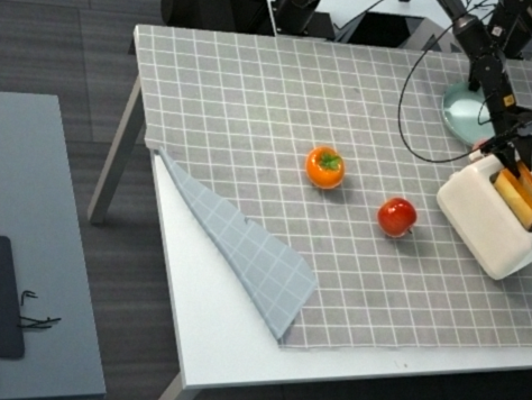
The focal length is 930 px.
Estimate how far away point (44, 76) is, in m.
2.75
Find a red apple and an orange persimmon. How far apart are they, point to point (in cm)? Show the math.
Red apple: pixel (393, 210), depth ≈ 187.5 cm
Orange persimmon: pixel (329, 166), depth ≈ 189.6 cm
Gap in the image plane ≈ 15.6 cm
Depth gap = 189.6 − 187.5 = 2.1 cm
Straight-line distance = √(gap in the image plane² + depth gap²) = √(15.6² + 2.1²) = 15.7 cm
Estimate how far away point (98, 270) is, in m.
2.51
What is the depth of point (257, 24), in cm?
243.8
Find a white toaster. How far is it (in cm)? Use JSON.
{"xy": [502, 243], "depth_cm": 187.6}
